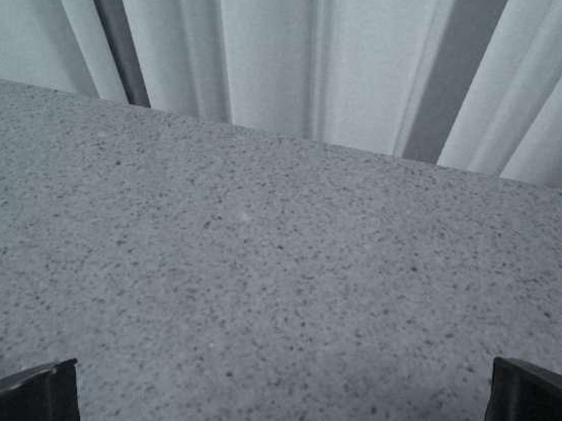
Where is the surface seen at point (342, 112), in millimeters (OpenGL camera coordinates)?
(52, 81, -338)

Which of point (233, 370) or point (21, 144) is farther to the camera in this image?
point (21, 144)

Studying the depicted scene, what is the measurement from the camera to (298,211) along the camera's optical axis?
29.1cm

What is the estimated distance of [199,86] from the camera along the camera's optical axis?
385 millimetres

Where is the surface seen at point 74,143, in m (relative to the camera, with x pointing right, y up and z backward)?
(-0.176, 0.057, -0.352)

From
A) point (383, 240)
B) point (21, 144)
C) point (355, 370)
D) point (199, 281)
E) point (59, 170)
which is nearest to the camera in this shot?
point (355, 370)

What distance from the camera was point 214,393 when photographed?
0.653 feet

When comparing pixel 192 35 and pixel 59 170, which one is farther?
pixel 192 35

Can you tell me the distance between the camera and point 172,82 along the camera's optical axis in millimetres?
386

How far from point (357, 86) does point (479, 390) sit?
227 mm

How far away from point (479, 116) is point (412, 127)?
0.171 ft

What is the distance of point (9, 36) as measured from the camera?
415 mm

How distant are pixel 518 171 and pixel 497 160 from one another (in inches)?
0.71

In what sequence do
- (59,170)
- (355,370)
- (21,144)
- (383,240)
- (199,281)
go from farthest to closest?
(21,144), (59,170), (383,240), (199,281), (355,370)

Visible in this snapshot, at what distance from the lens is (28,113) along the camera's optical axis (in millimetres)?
385

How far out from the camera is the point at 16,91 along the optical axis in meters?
0.415

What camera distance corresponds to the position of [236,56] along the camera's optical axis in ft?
1.092

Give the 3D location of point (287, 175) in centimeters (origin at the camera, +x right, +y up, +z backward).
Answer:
(0.5, 2.7, -32.0)

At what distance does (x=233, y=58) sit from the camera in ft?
1.095

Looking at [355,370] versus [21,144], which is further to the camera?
[21,144]

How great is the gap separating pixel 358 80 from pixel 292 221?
0.411ft

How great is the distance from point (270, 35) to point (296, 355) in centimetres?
24.3

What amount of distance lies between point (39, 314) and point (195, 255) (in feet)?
0.302
